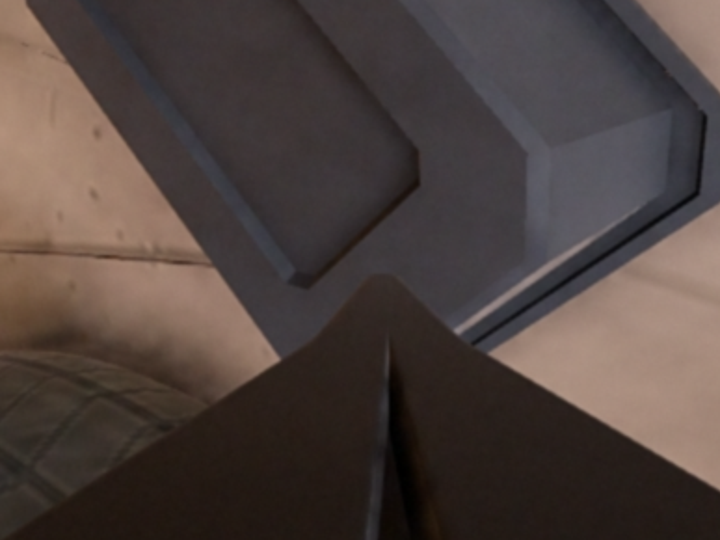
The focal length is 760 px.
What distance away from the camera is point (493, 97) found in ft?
0.445

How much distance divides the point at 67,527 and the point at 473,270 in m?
0.118

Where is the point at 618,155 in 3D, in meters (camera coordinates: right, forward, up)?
(0.054, 0.154, 0.024)

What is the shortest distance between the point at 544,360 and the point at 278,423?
17.7cm

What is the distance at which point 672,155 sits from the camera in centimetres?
17.1

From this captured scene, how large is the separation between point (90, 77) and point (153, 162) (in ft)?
0.099

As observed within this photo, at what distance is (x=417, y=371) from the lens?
0.065 m

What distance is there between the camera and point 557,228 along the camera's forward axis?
14.3 centimetres

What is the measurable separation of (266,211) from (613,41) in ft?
0.298

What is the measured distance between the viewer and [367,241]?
0.165 meters

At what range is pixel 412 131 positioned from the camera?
0.484ft

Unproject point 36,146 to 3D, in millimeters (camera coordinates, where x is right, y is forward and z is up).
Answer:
(-146, 339, 57)

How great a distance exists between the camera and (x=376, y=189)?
162 mm

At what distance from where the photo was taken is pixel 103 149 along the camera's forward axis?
1.015 ft

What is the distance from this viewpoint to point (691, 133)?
6.58 inches

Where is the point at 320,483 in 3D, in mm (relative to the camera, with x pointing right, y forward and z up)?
(-2, 45, -12)
